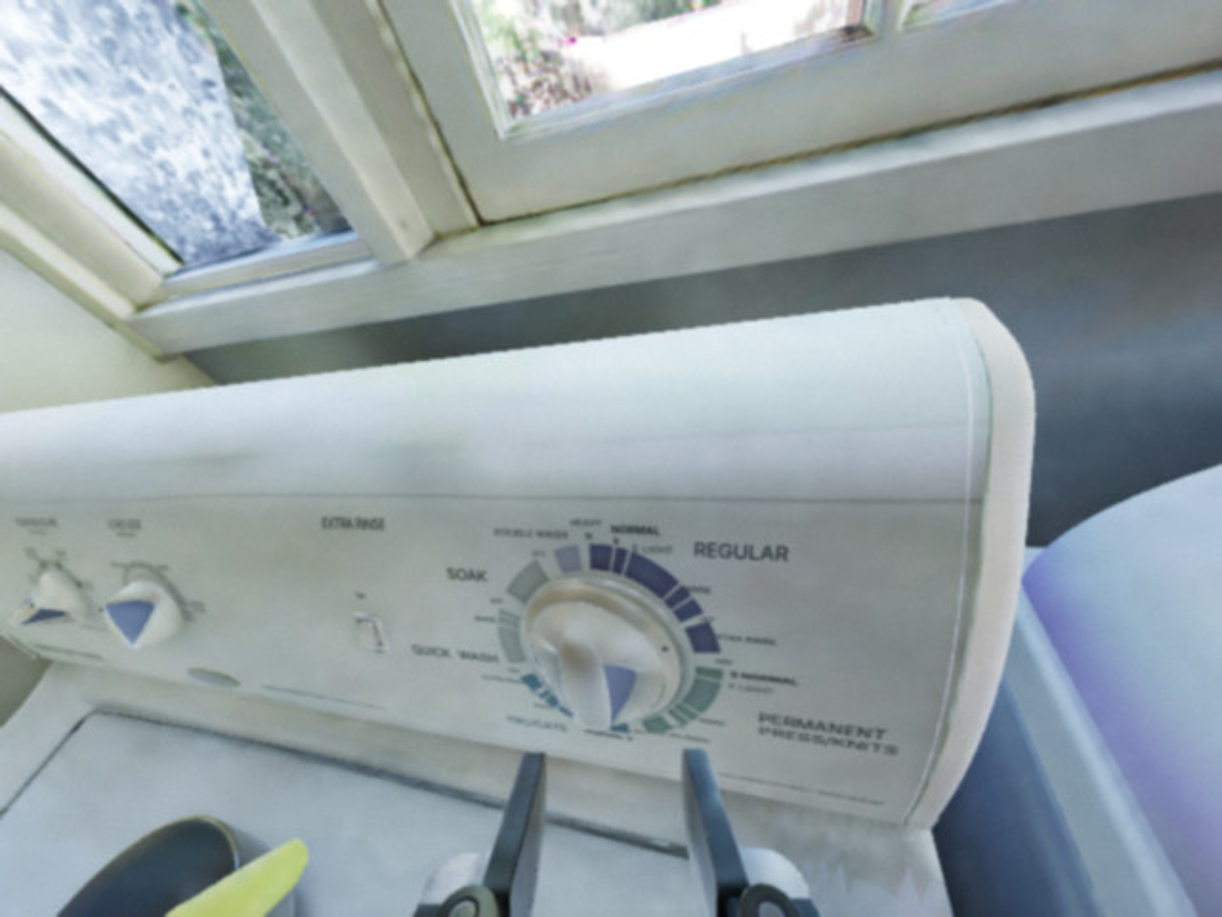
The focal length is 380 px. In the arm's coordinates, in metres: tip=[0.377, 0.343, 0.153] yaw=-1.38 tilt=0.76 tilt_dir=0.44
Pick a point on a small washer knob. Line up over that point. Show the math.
Small washer knob: pixel (142, 631)
Spot straight below the gripper: (662, 783)
Gap right in the picture: about -0.281 m
Gap up in the picture: about 0.068 m
Picture right, in the arm's axes = (cos(yaw), sin(yaw)) = (cos(-1.38), sin(-1.38)) = (0.190, -0.982)
Picture up, in the arm's axes = (-sin(yaw), cos(yaw)) = (0.982, 0.190)
Move = gap right * picture right + gap up * picture up = -0.281 * (0.190, -0.982) + 0.068 * (0.982, 0.190) = (0.013, 0.289) m
Target = tip + move = (0.377, 0.343) + (0.013, 0.289) = (0.390, 0.632) m
Length of the move = sqrt(0.013^2 + 0.289^2) = 0.289 m
Already lined up (within 0.02 m)? 0.289 >= 0.02, so no
